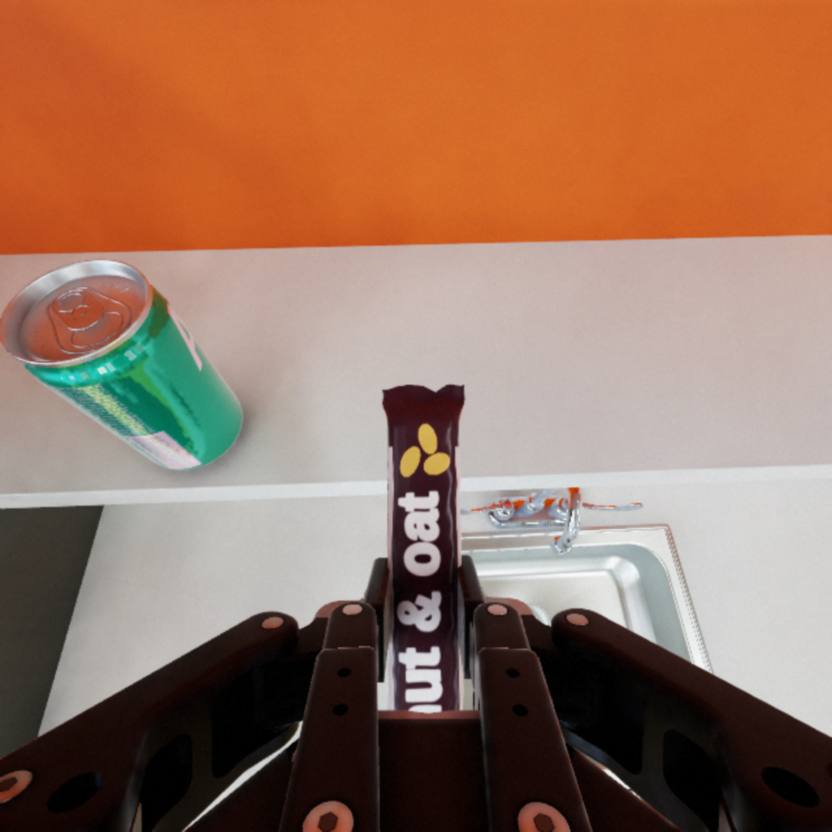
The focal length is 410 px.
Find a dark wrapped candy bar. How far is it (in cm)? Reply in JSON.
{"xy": [423, 533], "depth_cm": 13.4}
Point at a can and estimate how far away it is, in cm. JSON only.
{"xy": [163, 369], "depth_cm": 17.3}
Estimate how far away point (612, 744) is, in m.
0.091
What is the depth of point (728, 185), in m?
0.296
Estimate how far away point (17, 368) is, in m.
0.272
